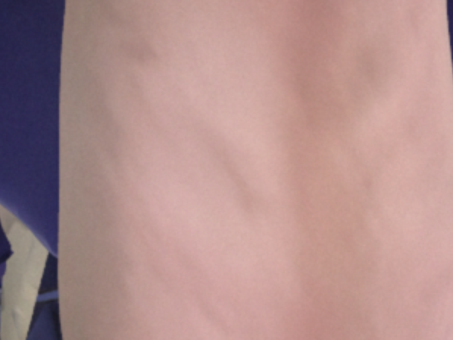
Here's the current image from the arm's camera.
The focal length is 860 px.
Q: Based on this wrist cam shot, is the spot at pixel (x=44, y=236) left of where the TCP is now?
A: yes
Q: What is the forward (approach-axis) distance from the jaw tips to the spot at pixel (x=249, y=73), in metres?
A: 0.012m forward.
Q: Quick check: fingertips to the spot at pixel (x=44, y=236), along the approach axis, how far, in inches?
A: Roughly 4.3in ahead of the tips.
